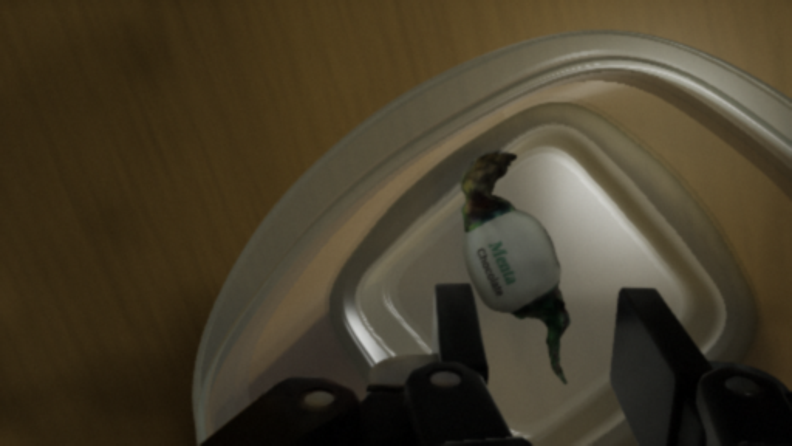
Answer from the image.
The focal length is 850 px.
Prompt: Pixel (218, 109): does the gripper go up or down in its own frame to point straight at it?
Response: Go up.

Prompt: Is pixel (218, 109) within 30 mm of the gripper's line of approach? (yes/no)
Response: No

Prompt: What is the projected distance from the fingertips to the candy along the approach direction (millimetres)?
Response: 21 mm in the pointing direction.

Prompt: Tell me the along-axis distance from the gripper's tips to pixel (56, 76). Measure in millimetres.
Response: I'd say 49 mm.

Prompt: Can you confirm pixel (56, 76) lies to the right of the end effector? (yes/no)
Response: No

